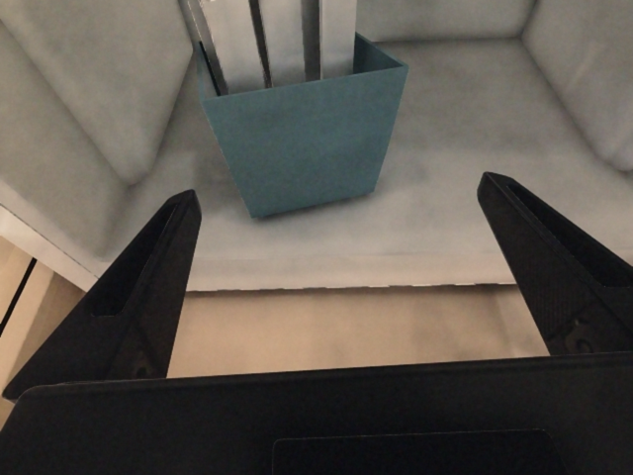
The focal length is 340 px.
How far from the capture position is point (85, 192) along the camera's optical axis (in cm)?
17.4

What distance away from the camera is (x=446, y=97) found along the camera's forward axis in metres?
0.252

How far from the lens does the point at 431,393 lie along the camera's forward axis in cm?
4.7

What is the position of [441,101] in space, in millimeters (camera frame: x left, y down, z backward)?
(-92, -100, -250)

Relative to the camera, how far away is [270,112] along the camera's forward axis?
0.436 ft

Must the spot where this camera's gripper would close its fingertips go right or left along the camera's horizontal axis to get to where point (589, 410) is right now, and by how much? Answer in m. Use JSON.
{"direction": "right", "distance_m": 0.029}

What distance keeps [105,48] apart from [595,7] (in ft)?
0.959

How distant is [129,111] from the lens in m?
0.197

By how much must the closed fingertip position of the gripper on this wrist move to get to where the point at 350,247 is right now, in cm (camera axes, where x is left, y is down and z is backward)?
(-1.2, 2.3, -6.5)

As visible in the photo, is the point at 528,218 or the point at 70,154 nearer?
the point at 528,218

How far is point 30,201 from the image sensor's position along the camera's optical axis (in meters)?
0.142

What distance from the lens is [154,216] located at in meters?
0.104

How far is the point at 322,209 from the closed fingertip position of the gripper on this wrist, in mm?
80

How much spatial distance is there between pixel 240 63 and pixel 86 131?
0.308 ft

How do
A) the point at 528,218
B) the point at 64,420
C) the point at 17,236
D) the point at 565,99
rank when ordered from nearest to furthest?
the point at 64,420, the point at 528,218, the point at 17,236, the point at 565,99

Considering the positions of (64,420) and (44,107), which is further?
(44,107)

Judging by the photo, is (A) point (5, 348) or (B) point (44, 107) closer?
(B) point (44, 107)

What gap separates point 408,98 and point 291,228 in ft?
0.466

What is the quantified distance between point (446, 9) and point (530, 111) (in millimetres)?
110

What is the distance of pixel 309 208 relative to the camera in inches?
7.91

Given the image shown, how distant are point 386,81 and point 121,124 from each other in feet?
0.483

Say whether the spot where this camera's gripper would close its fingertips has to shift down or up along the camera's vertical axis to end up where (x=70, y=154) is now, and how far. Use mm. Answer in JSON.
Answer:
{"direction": "up", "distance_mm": 23}

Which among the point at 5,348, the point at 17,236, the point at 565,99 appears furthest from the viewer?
the point at 565,99

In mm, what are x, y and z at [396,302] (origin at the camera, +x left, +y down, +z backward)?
(-54, 44, -228)

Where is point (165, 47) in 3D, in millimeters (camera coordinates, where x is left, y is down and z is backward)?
(109, -137, -244)

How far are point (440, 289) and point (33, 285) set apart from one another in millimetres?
262

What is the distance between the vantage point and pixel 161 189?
0.696ft
